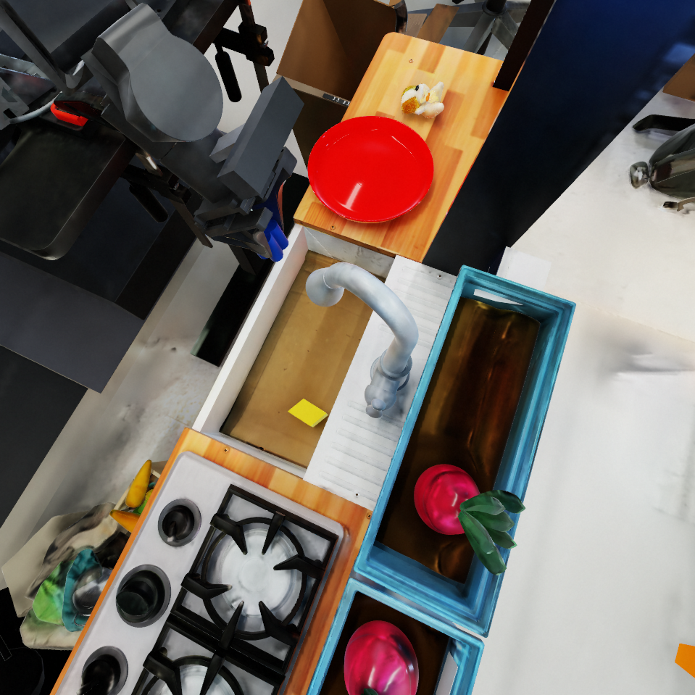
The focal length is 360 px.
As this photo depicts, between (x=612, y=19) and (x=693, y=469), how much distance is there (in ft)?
4.007

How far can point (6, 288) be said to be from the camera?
1102 mm

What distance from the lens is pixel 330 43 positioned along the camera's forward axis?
3.183 ft

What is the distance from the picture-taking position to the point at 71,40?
238 millimetres

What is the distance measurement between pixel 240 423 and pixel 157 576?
0.202m

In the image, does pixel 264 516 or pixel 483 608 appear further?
pixel 264 516

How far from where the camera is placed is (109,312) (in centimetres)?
108.4

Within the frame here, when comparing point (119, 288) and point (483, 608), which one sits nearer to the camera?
point (483, 608)

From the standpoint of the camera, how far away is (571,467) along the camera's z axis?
98.6 cm

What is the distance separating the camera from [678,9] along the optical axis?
0.183 metres

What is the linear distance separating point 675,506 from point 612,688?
18.00 inches

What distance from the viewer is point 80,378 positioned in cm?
103.2

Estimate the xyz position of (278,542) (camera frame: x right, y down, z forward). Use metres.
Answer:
(-0.077, 0.216, 0.399)

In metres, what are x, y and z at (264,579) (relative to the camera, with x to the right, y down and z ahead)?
(-0.090, 0.249, 0.387)

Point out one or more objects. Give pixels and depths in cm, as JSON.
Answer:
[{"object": "stove knob", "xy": [181, 527], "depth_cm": 39.5}, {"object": "toy radish", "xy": [439, 506], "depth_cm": 27.5}, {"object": "red plate", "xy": [384, 177], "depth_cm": 53.3}, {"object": "gray faucet", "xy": [330, 285], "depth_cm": 30.1}]

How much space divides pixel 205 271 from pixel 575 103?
3.516 ft

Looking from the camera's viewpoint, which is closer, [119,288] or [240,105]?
[119,288]

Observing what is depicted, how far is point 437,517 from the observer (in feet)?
0.911
